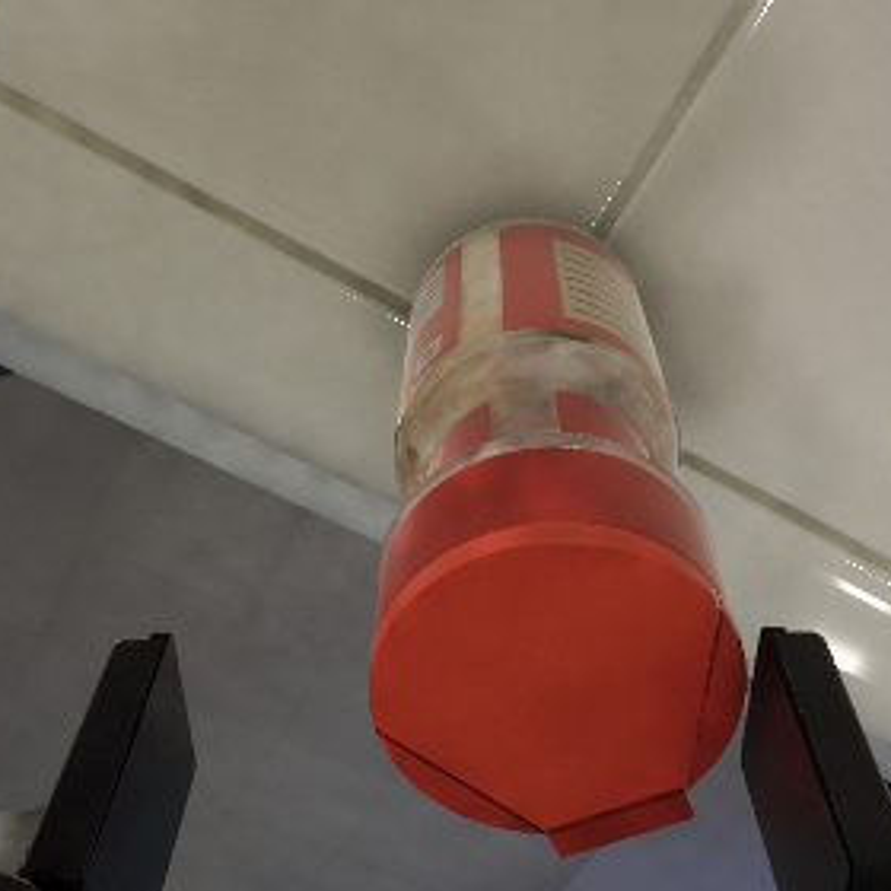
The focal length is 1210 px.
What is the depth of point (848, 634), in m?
0.272
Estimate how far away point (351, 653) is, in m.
1.424
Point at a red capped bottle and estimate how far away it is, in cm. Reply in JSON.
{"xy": [548, 596], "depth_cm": 13.2}
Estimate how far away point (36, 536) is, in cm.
133.8
